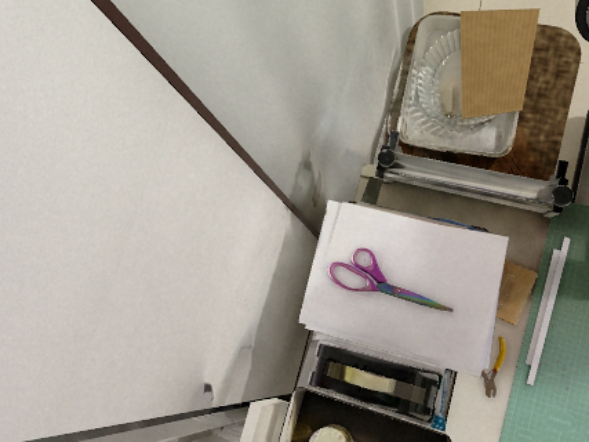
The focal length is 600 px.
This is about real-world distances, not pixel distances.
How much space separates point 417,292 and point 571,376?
1.053ft

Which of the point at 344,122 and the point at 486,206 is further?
the point at 344,122

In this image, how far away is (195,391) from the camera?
876 millimetres

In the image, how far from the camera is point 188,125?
0.669m

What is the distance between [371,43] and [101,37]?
41.62 inches

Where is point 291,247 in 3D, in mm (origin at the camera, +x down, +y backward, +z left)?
(53, -1175, 5)

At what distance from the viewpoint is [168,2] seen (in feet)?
1.918

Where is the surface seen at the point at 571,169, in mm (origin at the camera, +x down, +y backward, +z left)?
(-160, -1852, -857)

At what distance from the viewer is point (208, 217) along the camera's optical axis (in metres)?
0.779

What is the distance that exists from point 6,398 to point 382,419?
1.621ft

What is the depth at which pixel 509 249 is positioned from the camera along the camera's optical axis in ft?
3.603

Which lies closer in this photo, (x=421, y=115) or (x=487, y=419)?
(x=487, y=419)

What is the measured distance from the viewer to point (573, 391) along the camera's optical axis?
1019 millimetres

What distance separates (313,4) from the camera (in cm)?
101.3

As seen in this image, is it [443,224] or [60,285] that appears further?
[443,224]

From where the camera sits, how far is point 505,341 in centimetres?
106.4

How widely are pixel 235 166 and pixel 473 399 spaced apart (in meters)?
0.602
